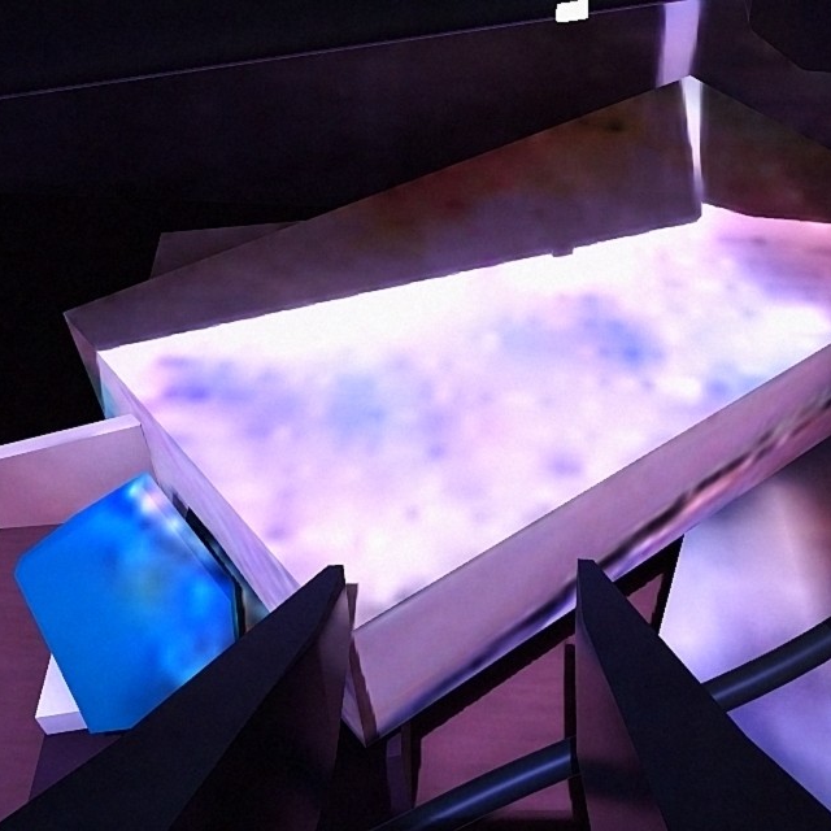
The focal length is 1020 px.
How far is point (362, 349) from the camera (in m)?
0.156
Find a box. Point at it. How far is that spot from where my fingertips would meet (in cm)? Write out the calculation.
Where the fingertips would meet: pixel (464, 603), depth ≈ 12.1 cm
Box: pixel (392, 336), depth ≈ 15.9 cm
Forward = object depth - fingertip depth = 15.9 - 12.1 = 3.8 cm
Right of the fingertips ≈ -1.4 cm
Down from the fingertips ≈ -3.5 cm
Total distance = √(forward² + right² + down²) = √(3.8² + (-1.4)² + (-3.5)²) = 5.4 cm
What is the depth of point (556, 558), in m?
0.147
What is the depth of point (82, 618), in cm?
14.6
